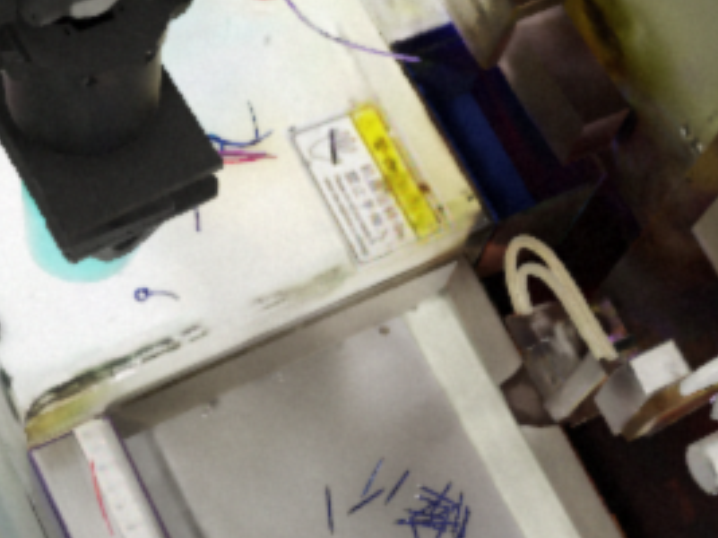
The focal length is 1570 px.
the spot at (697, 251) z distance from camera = 28.5 in
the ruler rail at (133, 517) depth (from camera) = 28.7 in
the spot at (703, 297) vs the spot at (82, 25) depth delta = 4.6 in
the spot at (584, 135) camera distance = 29.8 in
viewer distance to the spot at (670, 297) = 30.2 in
